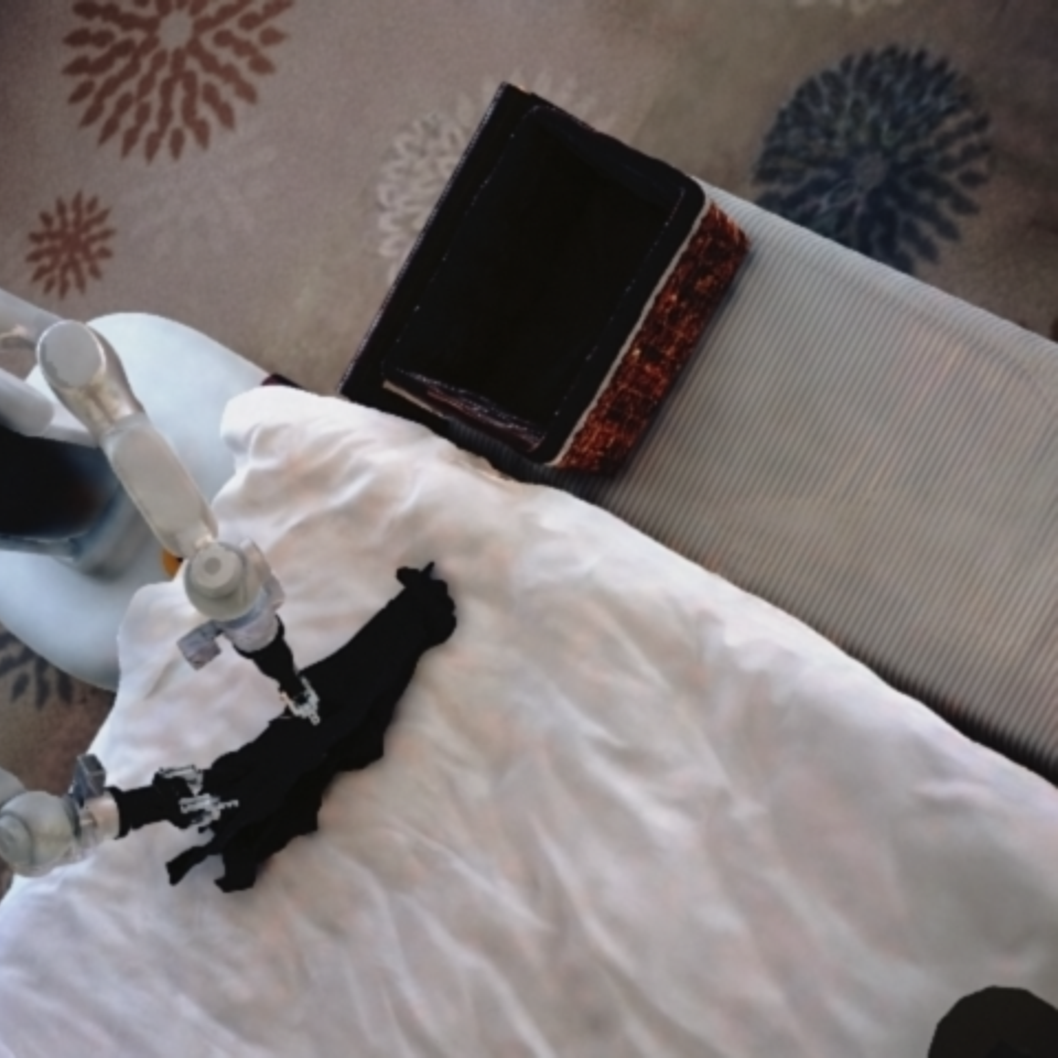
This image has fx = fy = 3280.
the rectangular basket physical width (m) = 0.35
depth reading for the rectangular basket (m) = 4.51
